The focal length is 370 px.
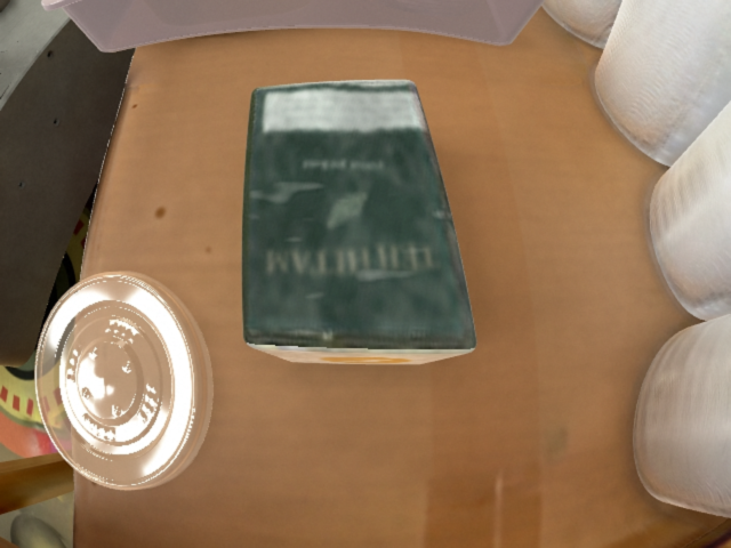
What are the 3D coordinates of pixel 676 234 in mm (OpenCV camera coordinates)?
(146, -18, 128)

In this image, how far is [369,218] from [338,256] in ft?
0.038

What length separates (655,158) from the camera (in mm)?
160

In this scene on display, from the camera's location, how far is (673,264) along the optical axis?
0.443ft

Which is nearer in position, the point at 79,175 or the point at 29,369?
the point at 79,175

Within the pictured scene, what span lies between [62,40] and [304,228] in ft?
1.372

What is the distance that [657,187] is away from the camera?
152 mm

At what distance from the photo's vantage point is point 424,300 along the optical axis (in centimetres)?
8.0

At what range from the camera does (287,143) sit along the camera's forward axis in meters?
0.089

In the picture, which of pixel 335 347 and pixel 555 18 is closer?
pixel 335 347

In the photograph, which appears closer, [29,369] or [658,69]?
[658,69]

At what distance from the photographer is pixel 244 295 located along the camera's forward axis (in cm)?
7.9

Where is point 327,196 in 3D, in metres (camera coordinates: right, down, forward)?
(-0.009, -0.018, 0.086)

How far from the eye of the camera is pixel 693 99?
4.42 inches

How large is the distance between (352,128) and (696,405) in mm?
154

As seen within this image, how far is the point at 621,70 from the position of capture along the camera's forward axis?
142mm
